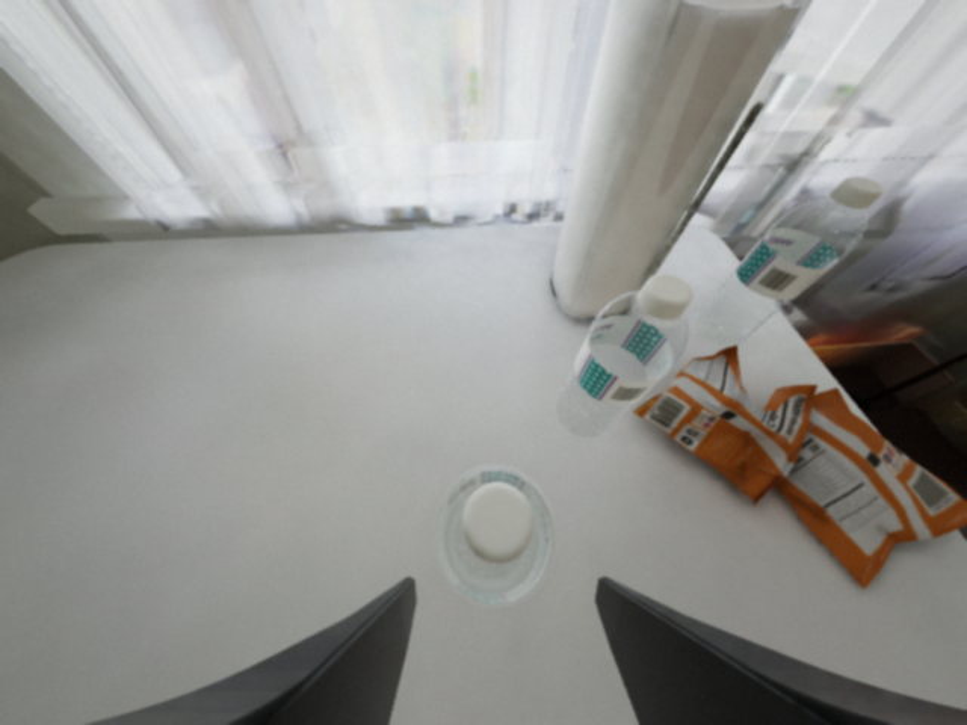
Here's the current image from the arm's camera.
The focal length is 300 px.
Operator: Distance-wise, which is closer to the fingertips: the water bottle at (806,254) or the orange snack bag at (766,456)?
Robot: orange snack bag
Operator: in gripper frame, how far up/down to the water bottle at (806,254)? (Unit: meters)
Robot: 0.112 up
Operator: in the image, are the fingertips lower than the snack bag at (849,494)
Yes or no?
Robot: Yes
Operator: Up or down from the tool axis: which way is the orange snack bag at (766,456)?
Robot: down
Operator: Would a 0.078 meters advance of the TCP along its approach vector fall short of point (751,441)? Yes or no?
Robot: Yes
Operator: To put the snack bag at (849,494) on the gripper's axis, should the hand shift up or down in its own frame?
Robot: down
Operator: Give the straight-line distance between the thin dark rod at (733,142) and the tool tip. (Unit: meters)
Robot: 0.340
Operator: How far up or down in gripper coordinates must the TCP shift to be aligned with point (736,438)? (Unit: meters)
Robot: 0.058 down
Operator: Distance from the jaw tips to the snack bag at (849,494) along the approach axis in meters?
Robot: 0.153
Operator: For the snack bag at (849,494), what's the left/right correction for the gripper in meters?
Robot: 0.332 right
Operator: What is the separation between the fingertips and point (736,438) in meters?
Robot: 0.307
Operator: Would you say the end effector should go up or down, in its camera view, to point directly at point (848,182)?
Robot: up
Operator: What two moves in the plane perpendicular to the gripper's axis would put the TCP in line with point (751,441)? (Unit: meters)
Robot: 0.250 right and 0.058 down
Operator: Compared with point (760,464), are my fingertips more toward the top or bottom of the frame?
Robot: Bottom
